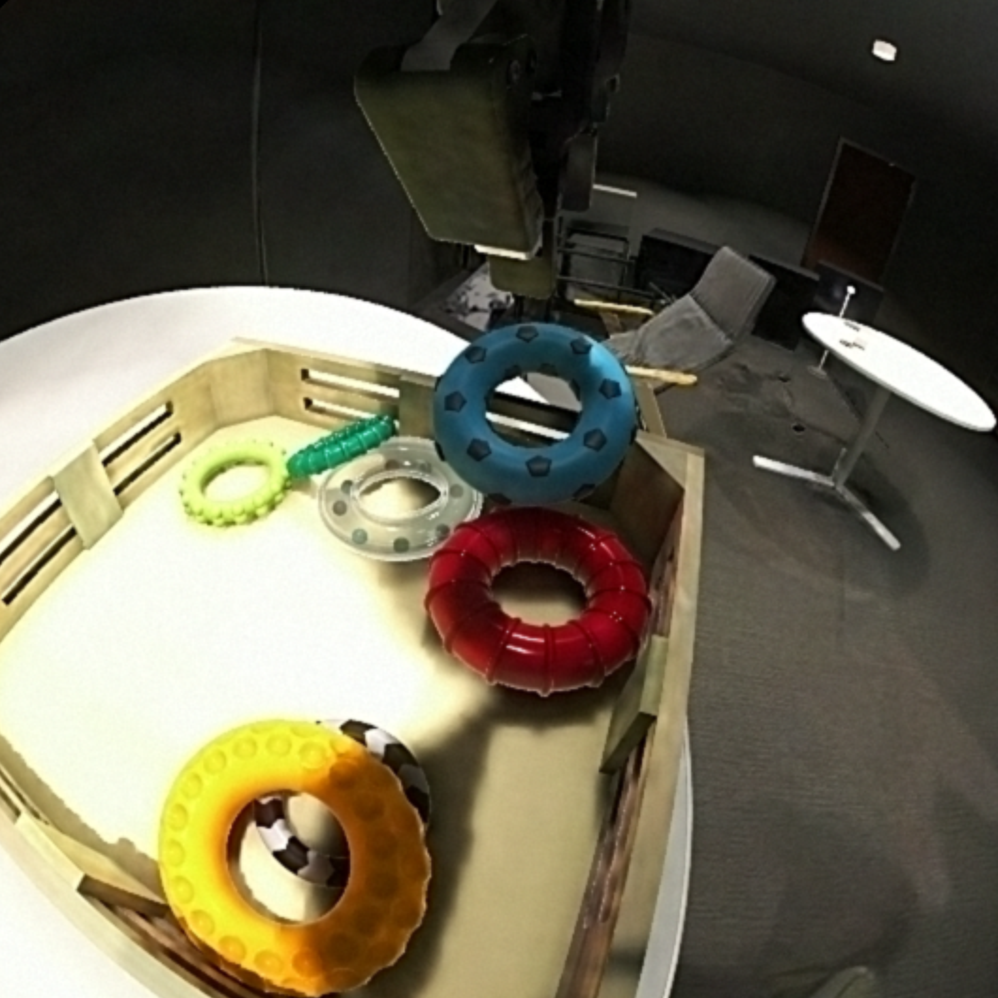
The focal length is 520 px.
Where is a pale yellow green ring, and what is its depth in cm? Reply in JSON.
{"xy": [202, 471], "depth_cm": 24.0}
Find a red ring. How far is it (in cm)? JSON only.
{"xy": [484, 556], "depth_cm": 21.3}
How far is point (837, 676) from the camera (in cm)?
150.8
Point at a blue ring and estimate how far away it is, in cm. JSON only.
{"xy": [464, 420], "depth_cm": 22.4}
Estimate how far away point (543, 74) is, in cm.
8.7
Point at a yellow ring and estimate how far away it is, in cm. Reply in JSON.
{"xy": [315, 955], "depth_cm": 9.2}
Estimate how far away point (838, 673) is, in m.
1.521
